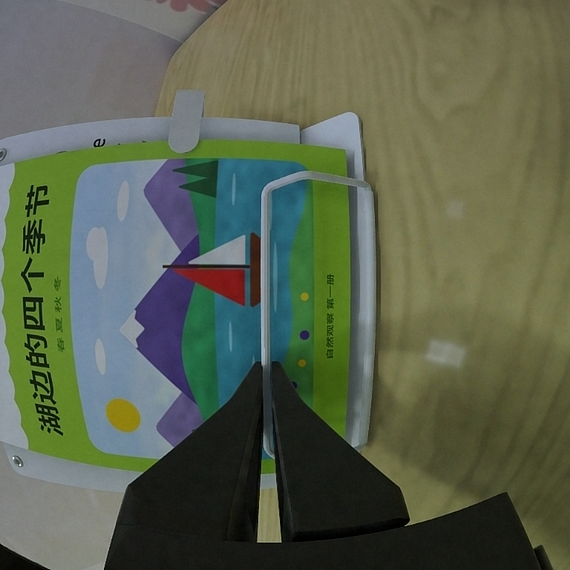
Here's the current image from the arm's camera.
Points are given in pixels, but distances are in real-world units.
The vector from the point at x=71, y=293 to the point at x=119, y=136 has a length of 8.2 cm.
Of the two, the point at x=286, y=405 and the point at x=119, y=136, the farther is the point at x=119, y=136.
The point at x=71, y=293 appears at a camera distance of 10.0 cm.
